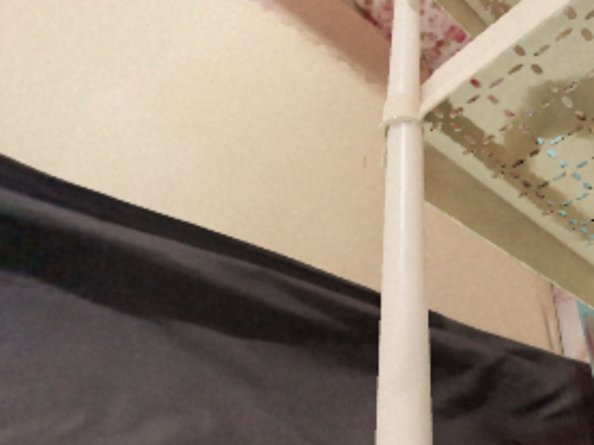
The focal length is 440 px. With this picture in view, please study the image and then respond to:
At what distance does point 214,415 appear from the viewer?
61.6 cm

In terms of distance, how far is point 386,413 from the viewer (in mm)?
149

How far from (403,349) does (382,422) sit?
0.024m

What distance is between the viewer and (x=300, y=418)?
2.125 ft

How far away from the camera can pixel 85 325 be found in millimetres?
641

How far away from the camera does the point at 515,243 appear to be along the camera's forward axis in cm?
31.2

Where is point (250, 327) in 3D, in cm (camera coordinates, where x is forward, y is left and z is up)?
(69.0, 4.4, -14.9)

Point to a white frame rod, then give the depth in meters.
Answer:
[405,398], 0.148 meters

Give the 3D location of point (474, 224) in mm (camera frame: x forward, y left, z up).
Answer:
(293, -131, -2)

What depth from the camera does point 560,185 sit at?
0.292 metres

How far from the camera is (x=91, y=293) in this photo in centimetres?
64.9

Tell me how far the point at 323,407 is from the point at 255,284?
0.205 metres

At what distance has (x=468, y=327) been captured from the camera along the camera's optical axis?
80.3 cm
